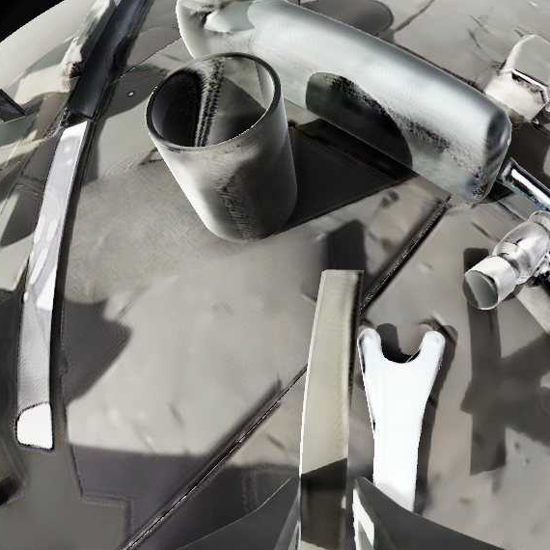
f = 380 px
<question>Determine whether the gripper is lined up with the silver spanner to a tolerance of 2 cm.</question>
<answer>nope</answer>
<question>Looking at the image, how far left or right of the fingertips is the small silver hammer near 541,279? A rough figure will do.</question>
<answer>11 cm right</answer>
<question>Moving forward 8.2 cm along where it's aimed, does the hand stay short of the silver spanner?</question>
<answer>nope</answer>
